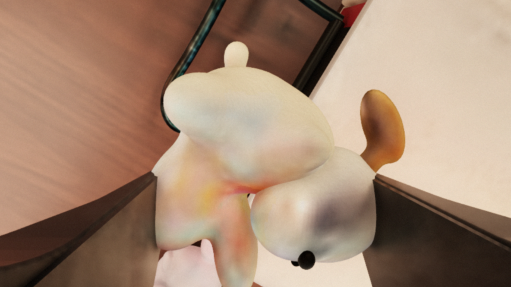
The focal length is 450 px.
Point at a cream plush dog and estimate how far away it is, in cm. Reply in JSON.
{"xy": [314, 222], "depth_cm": 9.7}
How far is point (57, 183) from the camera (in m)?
0.291
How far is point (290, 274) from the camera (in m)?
0.189
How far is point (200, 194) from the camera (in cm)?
10.7
